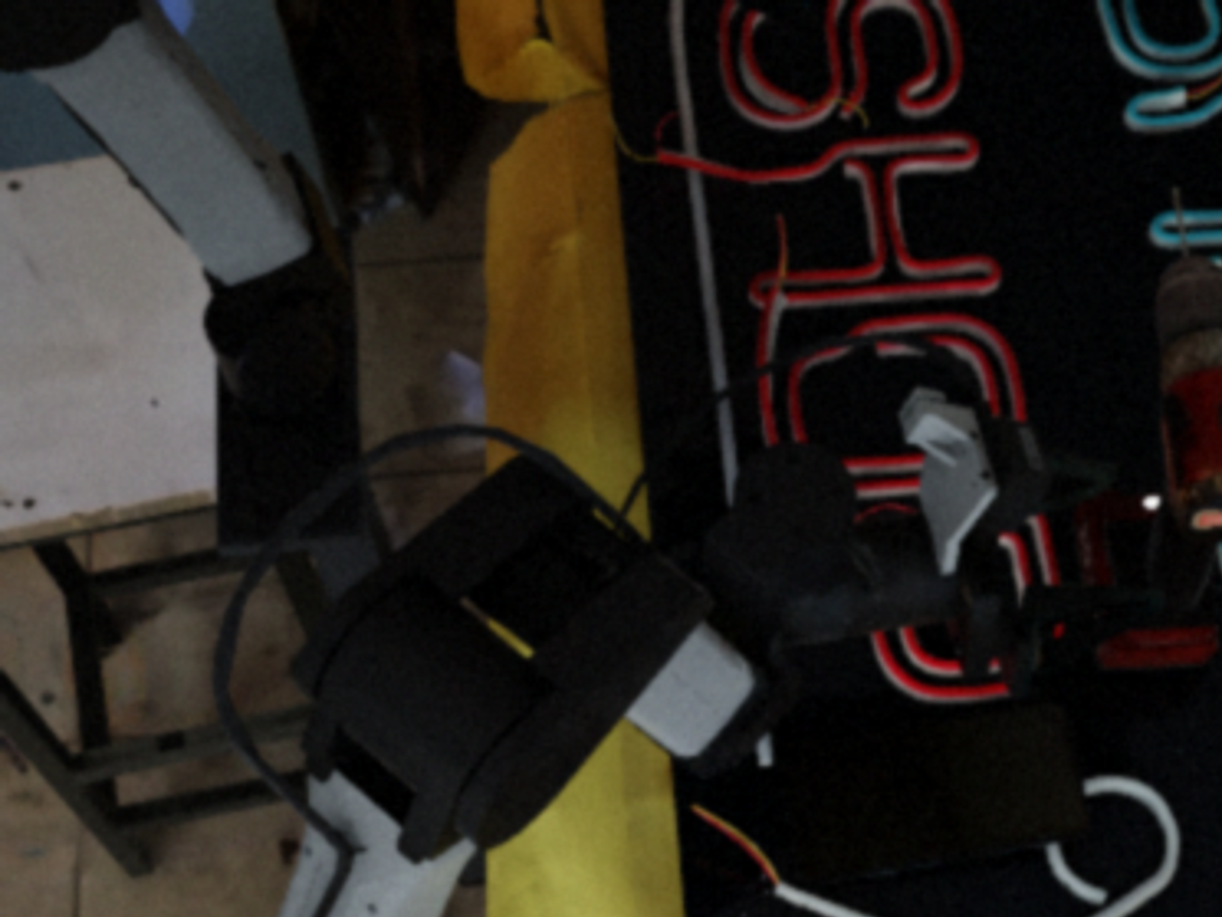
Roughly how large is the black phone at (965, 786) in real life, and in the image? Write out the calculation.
True size ~ 16.2 cm
Edges: (785, 818), (1080, 766)
Size in pixels = sqrt((1080 - 785)**2 + (818 - 766)**2) = 300 px
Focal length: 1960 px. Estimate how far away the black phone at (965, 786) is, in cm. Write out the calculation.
Distance = focal length * true size / size in pixels = 1960 * 16.2 / 300 = 105.8 cm
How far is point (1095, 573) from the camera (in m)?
1.082
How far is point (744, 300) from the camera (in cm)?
118.8
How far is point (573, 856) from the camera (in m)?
1.058
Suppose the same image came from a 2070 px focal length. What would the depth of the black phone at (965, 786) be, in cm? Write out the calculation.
Distance = focal length * true size / size in pixels = 2070 * 16.2 / 300 = 111.8 cm
